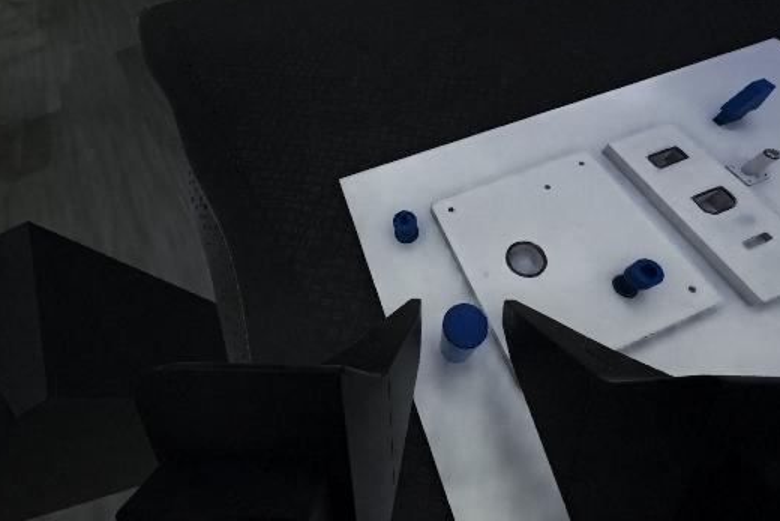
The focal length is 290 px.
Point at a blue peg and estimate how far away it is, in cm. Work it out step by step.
Pixel: (459, 341)
Edges: (441, 333), (487, 333)
Size in pixels = 487 − 441 = 46 px
True size ≈ 1.6 cm
Distance = focal length × true size / size in pixels = 290 × 1.6 / 46 = 10.1 cm
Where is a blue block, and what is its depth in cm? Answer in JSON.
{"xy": [744, 96], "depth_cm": 18.7}
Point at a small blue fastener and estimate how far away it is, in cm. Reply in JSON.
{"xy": [633, 275], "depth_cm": 13.1}
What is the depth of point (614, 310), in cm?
14.1
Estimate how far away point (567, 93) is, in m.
0.24
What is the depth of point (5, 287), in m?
0.18
